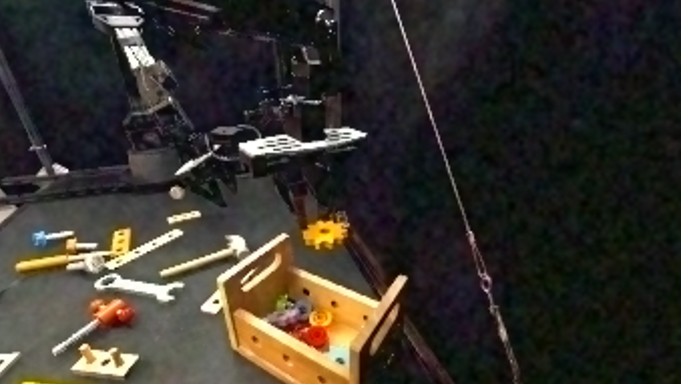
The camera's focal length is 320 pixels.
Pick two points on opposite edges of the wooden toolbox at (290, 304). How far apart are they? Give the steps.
Actual size ≈ 24.4 cm
Endpoints: (228, 271), (395, 359)
Size in the image = sqrt((395 - 228)^2 + (359 - 271)^2) = 189 px
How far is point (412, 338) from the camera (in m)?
0.446
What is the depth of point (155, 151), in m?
0.910
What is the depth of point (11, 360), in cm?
42.7
